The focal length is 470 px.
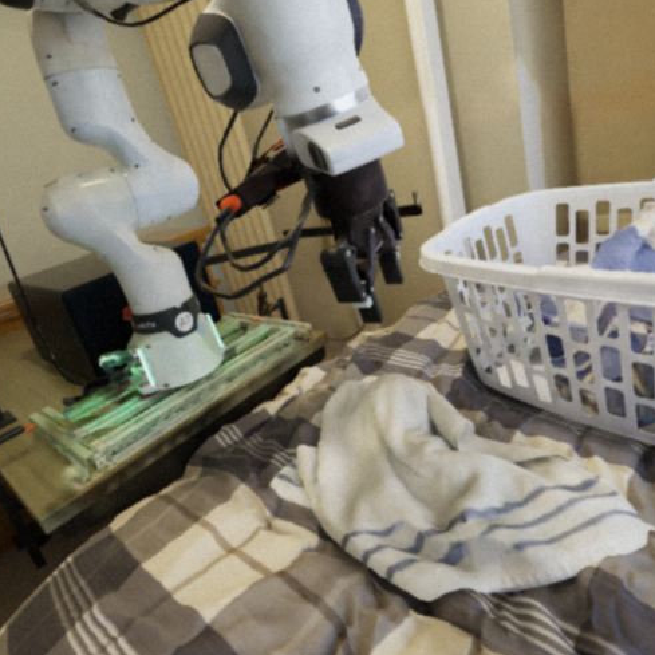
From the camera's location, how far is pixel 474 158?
6.098ft

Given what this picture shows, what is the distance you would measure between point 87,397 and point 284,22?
812mm

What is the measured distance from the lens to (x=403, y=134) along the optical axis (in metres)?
1.785

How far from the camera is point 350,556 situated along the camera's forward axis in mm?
534

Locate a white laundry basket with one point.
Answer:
(537, 382)

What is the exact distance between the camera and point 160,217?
31.30 inches

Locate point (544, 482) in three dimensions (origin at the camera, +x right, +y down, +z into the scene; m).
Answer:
(0.237, 0.168, 0.522)

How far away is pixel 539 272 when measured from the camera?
531 mm

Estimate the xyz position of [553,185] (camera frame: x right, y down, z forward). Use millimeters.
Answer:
(972, -613, 1964)

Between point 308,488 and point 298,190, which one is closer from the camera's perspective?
point 308,488

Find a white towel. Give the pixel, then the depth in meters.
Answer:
(403, 477), 0.567 meters

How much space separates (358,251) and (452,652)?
0.364 m

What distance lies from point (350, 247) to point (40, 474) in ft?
2.211

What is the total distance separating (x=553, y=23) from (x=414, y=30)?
2.325 ft

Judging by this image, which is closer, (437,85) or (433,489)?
(433,489)

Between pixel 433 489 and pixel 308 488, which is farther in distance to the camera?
pixel 308 488

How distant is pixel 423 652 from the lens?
434 mm

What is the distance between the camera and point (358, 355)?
91.3 centimetres

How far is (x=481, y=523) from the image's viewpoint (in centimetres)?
48.9
